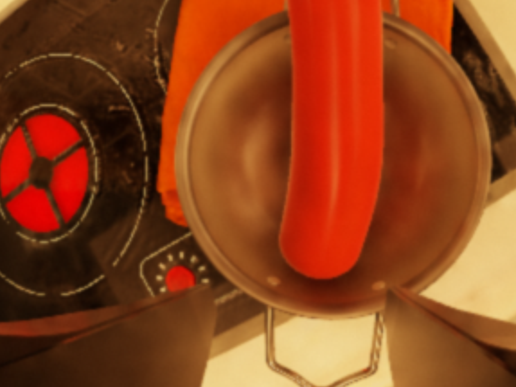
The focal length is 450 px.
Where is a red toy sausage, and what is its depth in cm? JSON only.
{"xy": [353, 0], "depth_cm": 11.1}
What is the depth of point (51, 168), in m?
0.172
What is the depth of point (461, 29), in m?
0.169
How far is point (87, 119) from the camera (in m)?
0.172
